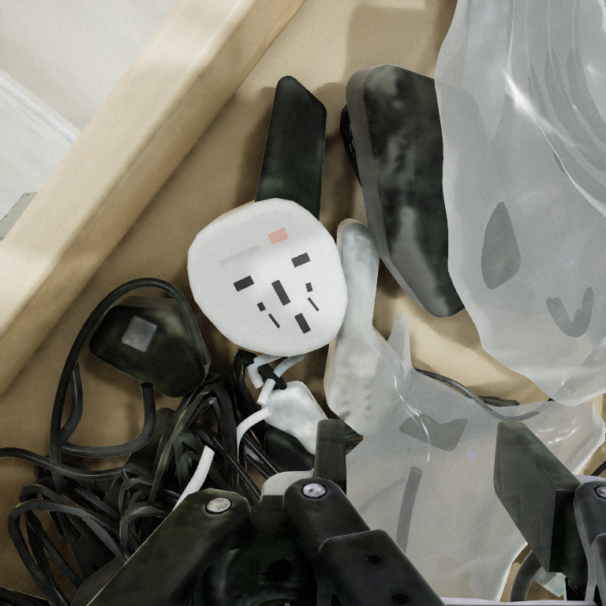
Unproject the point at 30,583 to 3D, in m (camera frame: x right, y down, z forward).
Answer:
(-0.130, 0.133, 0.280)

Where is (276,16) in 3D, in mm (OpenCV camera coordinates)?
(-9, -97, 200)

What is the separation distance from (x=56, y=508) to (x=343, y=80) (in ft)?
0.661

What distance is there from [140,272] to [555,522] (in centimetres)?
18.3

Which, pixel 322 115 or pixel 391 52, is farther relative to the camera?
pixel 391 52

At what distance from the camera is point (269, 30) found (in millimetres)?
206

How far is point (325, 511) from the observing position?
0.113 meters

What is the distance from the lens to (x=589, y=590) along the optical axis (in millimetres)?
103

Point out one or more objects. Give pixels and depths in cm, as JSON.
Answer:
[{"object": "white adapter", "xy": [283, 277], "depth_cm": 21.0}, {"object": "flat black slab", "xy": [304, 115], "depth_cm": 20.6}]

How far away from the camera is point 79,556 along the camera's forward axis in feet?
0.832

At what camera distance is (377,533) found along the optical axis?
0.099m

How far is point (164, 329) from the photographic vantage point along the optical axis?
0.228 metres

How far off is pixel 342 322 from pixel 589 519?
0.413 feet

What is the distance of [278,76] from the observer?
0.767ft

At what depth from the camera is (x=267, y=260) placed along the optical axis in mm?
206

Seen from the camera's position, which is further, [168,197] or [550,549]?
[168,197]

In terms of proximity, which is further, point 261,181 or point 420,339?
point 420,339

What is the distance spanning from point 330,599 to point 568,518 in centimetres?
6.1
